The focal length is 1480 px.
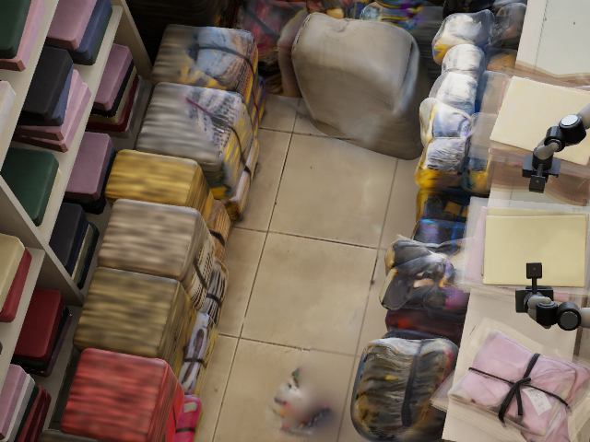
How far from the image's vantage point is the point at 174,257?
4.762m

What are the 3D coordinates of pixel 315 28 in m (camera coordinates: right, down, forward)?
(0.072, -0.672, 5.154)

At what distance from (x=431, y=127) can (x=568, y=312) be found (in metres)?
1.109

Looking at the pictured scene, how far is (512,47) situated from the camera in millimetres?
4846

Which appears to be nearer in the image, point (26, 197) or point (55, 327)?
point (26, 197)

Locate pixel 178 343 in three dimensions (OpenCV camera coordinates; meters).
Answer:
(-0.381, 0.402, 4.833)

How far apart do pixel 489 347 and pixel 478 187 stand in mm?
791

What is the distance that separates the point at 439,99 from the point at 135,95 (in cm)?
119.6

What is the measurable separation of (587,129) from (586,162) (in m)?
0.106

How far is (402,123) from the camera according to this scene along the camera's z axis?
16.815 feet

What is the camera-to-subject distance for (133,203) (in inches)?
191.70

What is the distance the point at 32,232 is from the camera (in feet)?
14.861

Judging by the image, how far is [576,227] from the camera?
166.93 inches

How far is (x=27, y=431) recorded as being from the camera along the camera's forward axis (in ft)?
15.798

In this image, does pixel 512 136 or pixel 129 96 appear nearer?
pixel 512 136

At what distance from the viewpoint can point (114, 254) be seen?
4.795m

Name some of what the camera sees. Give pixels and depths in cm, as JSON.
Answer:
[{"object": "large grey sack", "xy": [355, 98], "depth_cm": 514.6}]

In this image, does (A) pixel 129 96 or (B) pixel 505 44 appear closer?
(B) pixel 505 44
